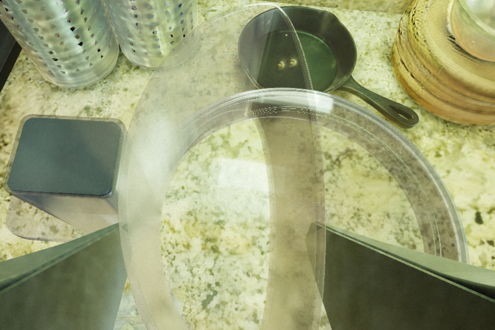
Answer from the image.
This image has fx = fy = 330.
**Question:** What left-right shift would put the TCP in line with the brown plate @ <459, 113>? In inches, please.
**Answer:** 12.0 in to the right, more or less.

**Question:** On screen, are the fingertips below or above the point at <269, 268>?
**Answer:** The fingertips appear above the point at <269, 268> in the image.

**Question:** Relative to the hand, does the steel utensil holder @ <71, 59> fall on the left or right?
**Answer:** That's left.

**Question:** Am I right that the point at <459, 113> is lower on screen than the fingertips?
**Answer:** No.

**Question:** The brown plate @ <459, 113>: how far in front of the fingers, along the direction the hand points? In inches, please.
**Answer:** The brown plate @ <459, 113> is 10.6 in ahead.

